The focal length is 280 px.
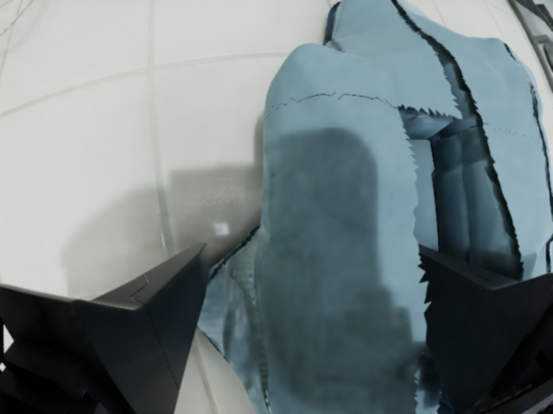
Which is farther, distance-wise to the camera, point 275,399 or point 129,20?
point 129,20

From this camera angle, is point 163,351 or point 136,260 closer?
point 163,351

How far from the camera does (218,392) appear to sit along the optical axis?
0.395 feet

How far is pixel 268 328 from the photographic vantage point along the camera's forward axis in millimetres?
76

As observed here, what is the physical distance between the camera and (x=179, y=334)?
0.244ft

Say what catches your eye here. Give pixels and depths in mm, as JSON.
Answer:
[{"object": "grate", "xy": [541, 58], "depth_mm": 224}]

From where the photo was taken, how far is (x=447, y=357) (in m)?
0.070

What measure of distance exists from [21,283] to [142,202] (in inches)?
3.48

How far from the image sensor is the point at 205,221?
12.5cm

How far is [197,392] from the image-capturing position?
11.8cm

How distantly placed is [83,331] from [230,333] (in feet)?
0.215

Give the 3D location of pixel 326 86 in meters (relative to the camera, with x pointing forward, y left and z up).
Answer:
(0.072, -0.014, 0.034)

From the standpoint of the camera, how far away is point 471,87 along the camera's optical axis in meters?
0.084

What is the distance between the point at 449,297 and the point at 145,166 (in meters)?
0.134

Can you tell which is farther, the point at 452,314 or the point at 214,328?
the point at 214,328

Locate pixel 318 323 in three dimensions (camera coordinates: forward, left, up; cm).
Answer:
(6.5, -1.0, -2.9)

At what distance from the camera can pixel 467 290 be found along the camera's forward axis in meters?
0.065

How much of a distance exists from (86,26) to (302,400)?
209mm
